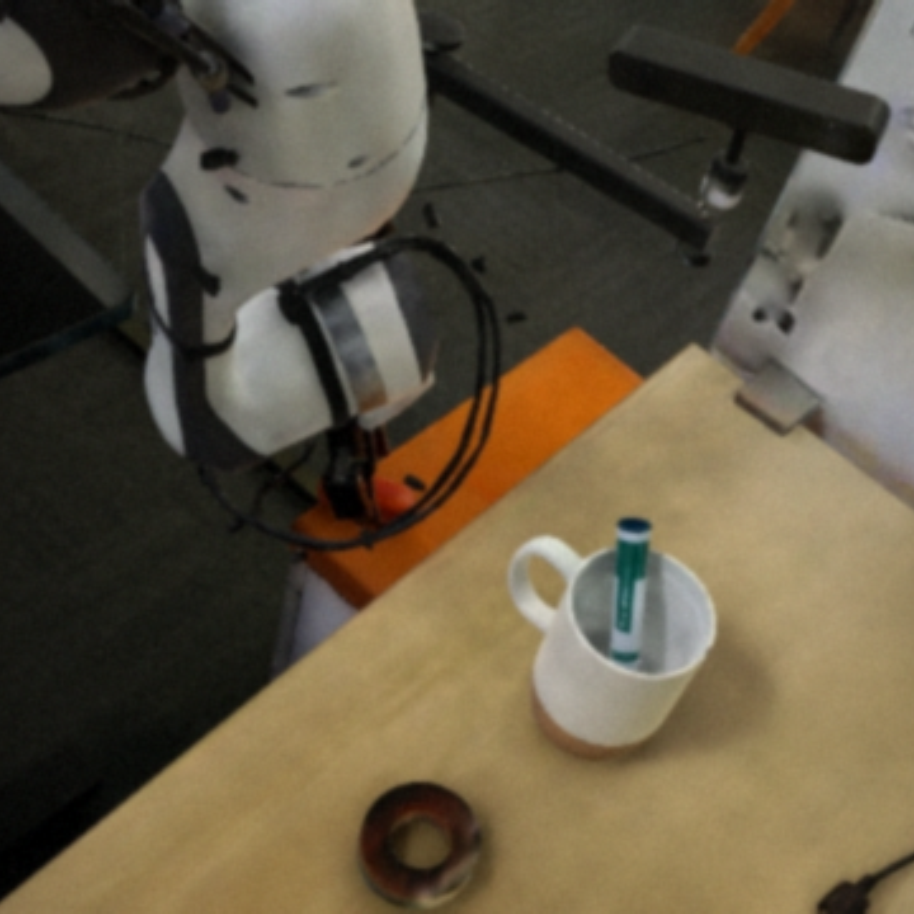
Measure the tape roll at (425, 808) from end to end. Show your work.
Physical size ≈ 6.8 cm
Edges: (389, 903), (446, 788)
Size in pixels = √((446 - 389)² + (903 - 788)²) = 128 px
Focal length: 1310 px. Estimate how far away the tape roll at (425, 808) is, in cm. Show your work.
Distance from the camera = focal length × physical size / size in pixels = 1310 × 6.8 / 128 = 69.6 cm
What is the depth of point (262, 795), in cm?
72.2
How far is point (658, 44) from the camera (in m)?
0.791
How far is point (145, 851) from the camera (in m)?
0.685
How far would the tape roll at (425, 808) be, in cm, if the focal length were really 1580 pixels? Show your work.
Distance from the camera = focal length × physical size / size in pixels = 1580 × 6.8 / 128 = 83.9 cm
